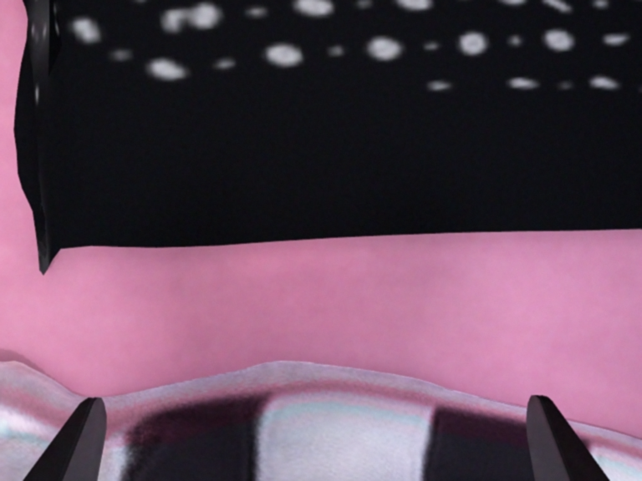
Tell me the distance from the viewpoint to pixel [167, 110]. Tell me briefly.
Somewhere near 223 mm.

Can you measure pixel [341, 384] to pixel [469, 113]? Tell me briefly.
Just about 92 mm.

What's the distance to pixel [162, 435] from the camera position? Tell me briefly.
I'd say 218 mm.

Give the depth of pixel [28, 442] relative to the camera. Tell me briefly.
It's about 215 mm away.

